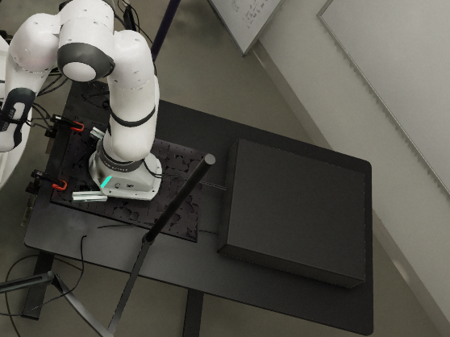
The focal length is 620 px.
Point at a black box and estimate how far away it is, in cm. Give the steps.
Position in the image: (262, 180)
Opposite edges: (223, 194), (364, 231)
Span in pixels = sqrt((364 - 223)**2 + (231 - 194)**2) = 146 px
True span ~ 45.2 cm
Distance from the camera = focal length * true span / span in pixels = 620 * 45.2 / 146 = 191.9 cm
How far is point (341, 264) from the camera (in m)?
1.86
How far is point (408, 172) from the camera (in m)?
2.72
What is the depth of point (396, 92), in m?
2.63
